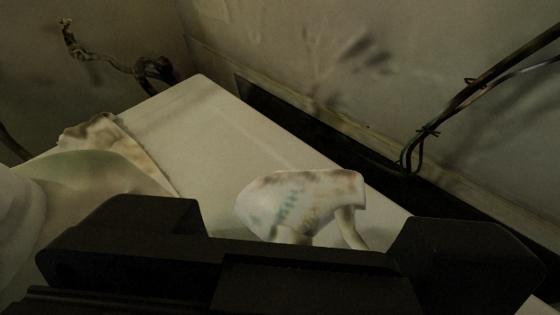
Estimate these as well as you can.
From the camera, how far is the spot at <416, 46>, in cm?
Around 25.5 cm.
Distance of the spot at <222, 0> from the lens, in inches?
Around 18.4 in.
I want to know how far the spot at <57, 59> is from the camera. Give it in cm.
Around 53.8 cm.
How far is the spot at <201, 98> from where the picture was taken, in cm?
Around 42.5 cm.
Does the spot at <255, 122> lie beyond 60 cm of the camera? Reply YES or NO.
NO.
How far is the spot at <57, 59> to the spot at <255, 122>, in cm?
Around 53.2 cm.
